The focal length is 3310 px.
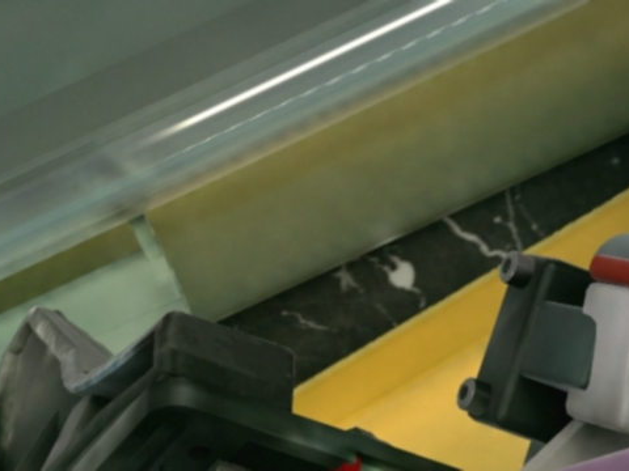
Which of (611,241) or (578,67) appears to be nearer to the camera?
(611,241)

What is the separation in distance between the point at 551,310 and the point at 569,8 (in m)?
0.21

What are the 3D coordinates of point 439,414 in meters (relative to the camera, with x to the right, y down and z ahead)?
(0.027, 0.039, 0.723)

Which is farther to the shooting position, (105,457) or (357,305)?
(357,305)

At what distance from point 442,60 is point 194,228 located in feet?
0.27

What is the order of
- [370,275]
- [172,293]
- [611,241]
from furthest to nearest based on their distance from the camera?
[370,275] → [172,293] → [611,241]

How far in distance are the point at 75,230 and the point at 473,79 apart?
0.317 feet

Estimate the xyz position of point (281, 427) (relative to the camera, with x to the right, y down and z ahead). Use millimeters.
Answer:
(-5, 27, 467)

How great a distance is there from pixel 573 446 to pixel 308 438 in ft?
0.16

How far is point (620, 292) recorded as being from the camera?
1.376ft

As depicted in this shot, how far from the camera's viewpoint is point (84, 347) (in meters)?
0.55

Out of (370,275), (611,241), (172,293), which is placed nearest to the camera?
(611,241)

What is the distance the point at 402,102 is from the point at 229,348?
0.693 ft

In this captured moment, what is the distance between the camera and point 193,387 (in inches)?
18.21

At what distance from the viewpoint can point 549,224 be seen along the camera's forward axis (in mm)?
739

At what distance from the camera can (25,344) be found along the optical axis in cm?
58.1

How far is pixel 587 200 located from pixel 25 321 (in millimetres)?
196

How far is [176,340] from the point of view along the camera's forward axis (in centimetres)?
46.7

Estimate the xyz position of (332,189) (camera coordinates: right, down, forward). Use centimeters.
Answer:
(0.4, -1.0, 69.9)

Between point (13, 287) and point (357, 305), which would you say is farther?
point (357, 305)

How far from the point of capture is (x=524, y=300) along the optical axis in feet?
1.46

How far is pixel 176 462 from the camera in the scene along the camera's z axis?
1.544 ft

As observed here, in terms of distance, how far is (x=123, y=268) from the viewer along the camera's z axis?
64.9 cm
